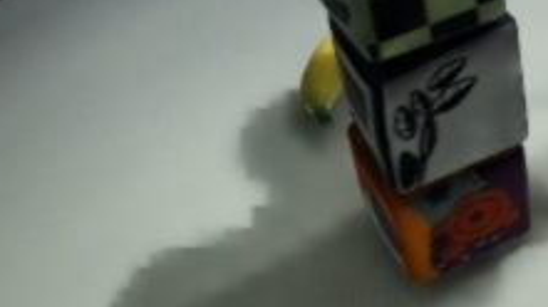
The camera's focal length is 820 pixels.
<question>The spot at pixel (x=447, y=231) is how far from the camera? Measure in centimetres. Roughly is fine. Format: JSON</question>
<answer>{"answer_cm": 45}</answer>
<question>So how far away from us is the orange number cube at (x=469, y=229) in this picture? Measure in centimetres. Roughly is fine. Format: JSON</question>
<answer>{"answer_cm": 46}</answer>
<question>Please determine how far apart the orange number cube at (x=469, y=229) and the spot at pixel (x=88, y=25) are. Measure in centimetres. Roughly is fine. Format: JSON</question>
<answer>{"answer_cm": 50}</answer>
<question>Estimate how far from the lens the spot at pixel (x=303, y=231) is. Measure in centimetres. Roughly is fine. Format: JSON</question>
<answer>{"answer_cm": 54}</answer>
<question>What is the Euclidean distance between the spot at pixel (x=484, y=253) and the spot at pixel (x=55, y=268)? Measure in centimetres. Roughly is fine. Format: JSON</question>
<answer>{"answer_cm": 29}</answer>
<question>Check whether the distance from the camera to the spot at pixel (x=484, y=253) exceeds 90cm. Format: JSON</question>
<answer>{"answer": false}</answer>
